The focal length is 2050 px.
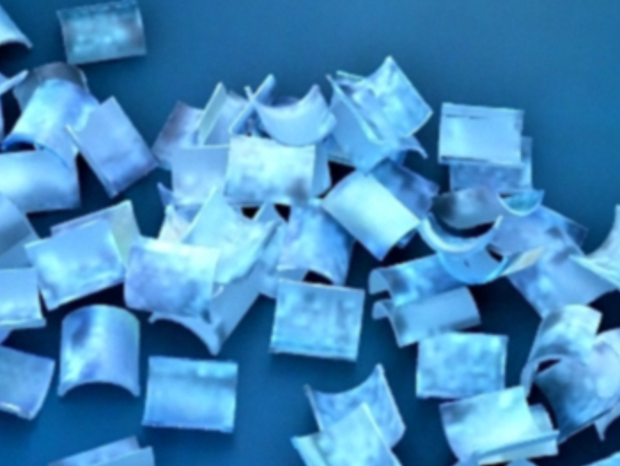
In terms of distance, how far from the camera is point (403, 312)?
289 mm

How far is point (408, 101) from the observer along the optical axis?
304 mm

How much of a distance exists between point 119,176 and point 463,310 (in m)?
0.057

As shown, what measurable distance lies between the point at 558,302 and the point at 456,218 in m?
0.020

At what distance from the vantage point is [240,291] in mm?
295

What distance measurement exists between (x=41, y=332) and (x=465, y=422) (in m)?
0.063

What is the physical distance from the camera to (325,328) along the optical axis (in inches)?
11.62

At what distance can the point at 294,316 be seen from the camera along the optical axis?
0.295m

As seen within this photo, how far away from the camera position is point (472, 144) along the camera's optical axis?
31.2cm

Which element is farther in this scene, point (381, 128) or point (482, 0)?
point (482, 0)

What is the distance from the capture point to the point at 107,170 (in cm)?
30.7

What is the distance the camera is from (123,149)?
30.9 centimetres

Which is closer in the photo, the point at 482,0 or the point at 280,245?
the point at 280,245

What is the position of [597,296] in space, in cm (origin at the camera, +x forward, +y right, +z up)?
(29.5, 4.1, -0.9)

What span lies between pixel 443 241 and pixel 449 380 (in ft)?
0.064

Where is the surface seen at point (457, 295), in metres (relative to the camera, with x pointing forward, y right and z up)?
(0.292, 0.021, -0.009)

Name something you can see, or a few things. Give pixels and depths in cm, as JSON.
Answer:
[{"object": "small curved fragment", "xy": [459, 209], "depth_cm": 30.1}]
